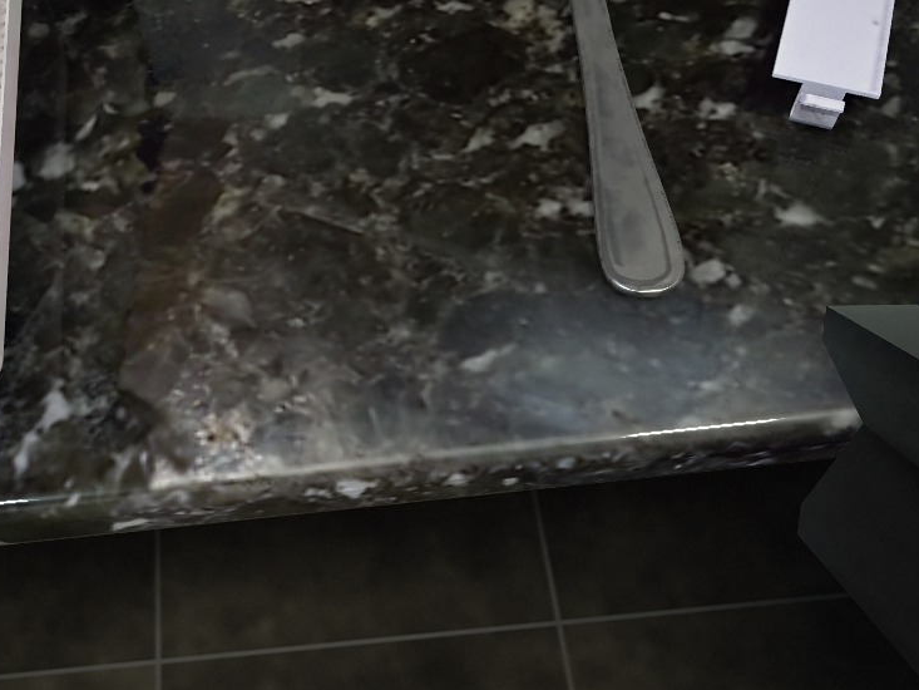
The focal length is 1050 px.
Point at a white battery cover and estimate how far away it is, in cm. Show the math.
Position in the image: (821, 42)
Endpoints: (777, 52), (883, 68)
Size in pixels = √((883 - 777)² + (68 - 52)²) = 107 px
Real size ≈ 2.9 cm
Distance from the camera = focal length · real size / size in pixels = 1050 · 2.9 / 107 = 28.5 cm
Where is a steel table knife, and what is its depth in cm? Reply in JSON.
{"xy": [631, 197], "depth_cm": 28.6}
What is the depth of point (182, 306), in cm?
28.3
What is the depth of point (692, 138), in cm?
29.9
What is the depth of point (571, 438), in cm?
25.7
